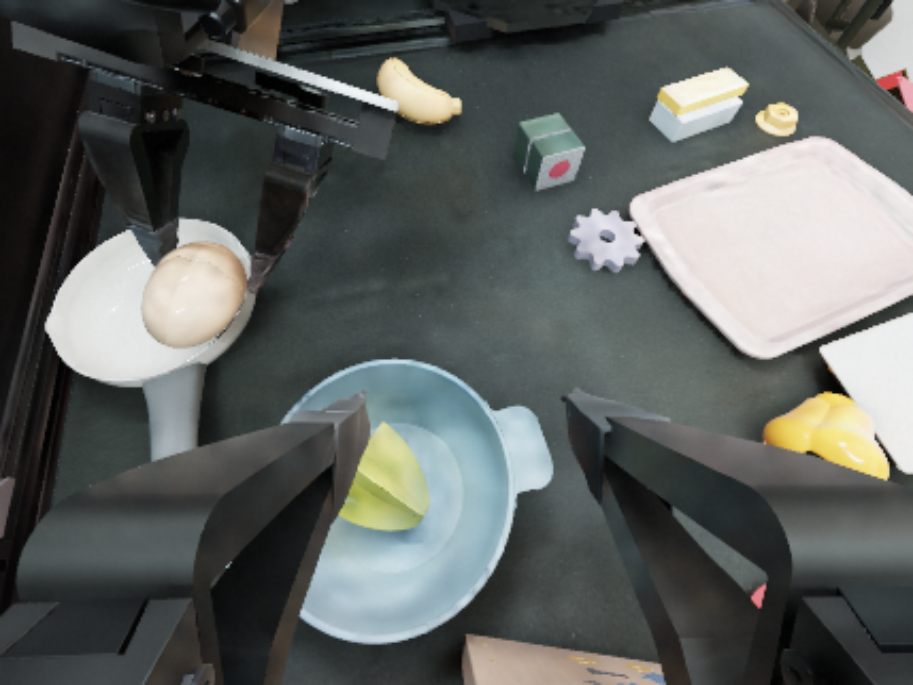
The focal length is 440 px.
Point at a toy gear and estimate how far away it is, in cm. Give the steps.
Location: (590, 232)
Edges: (574, 221), (636, 260)
Size in the image = sqrt((636 - 574)^2 + (260 - 221)^2) = 73 px
Actual size: about 5.3 cm
Depth = focal length * actual size / size in the image = 440 * 5.3 / 73 = 31.9 cm
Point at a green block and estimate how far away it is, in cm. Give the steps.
Location: (552, 171)
Edges: (525, 167), (582, 153)
Size in the image = sqrt((582 - 525)^2 + (167 - 153)^2) = 59 px
Actual size: about 4.5 cm
Depth = focal length * actual size / size in the image = 440 * 4.5 / 59 = 33.6 cm
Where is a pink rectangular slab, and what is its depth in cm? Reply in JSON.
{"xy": [816, 264], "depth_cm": 32.8}
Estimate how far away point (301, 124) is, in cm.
19.3
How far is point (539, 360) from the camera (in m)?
0.288
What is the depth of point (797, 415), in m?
0.241
